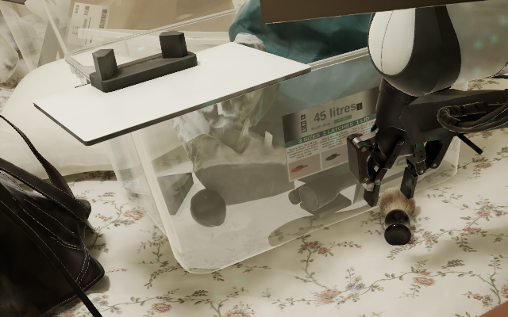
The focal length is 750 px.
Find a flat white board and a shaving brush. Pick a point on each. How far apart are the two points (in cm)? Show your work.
Flat white board: at (243, 67), depth: about 96.2 cm
Shaving brush: at (401, 223), depth: about 101.3 cm
Difference in the image plane: about 29.7 cm
Depth difference = 101.3 - 96.2 = 5.1 cm
Total distance = sqrt(difference in the image plane^2 + depth difference^2) = sqrt(29.7^2 + 5.1^2) = 30.1 cm
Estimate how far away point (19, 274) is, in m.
0.947
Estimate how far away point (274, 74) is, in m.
0.917
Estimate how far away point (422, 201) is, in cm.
111.3
